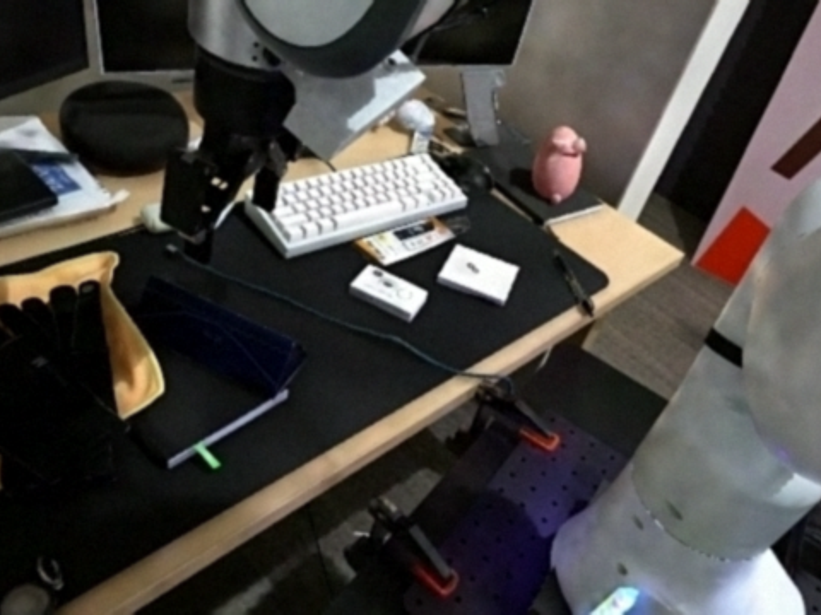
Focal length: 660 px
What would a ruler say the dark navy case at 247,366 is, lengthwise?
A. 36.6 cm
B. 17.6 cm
B
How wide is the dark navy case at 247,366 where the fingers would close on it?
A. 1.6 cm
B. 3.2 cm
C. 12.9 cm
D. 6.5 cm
D
